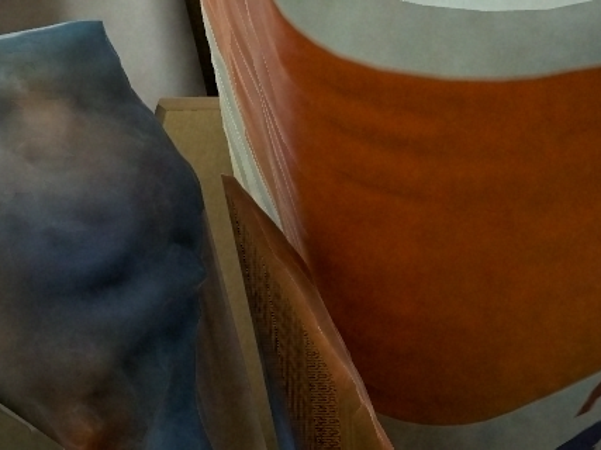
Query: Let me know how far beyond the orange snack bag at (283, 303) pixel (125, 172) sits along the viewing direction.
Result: 0.030 m
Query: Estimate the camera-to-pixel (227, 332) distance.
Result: 0.293 m
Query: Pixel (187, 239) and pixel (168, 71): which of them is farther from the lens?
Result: Pixel (168, 71)
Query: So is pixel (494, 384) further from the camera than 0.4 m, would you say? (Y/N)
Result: N
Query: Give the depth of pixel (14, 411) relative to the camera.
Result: 0.207 m
